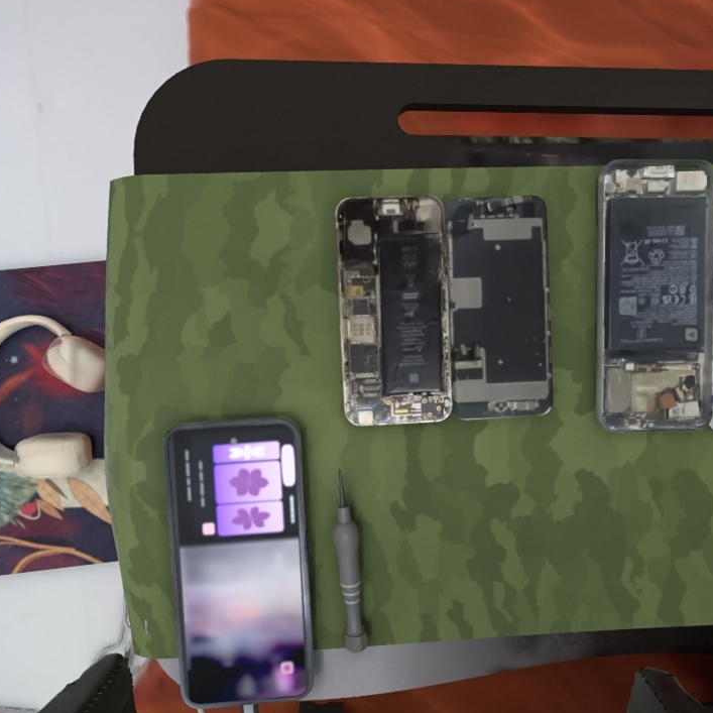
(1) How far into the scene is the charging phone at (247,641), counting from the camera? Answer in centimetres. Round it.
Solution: Measured from the camera, the charging phone at (247,641) is 31 cm away.
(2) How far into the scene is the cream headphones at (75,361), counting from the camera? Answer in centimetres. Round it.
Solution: Measured from the camera, the cream headphones at (75,361) is 54 cm away.
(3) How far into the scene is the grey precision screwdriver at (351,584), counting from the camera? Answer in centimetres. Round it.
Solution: Measured from the camera, the grey precision screwdriver at (351,584) is 31 cm away.
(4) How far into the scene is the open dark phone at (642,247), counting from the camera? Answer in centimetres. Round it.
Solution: Measured from the camera, the open dark phone at (642,247) is 32 cm away.
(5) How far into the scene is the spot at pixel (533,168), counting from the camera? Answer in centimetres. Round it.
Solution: Measured from the camera, the spot at pixel (533,168) is 32 cm away.
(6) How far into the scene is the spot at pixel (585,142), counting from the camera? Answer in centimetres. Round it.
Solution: Measured from the camera, the spot at pixel (585,142) is 33 cm away.
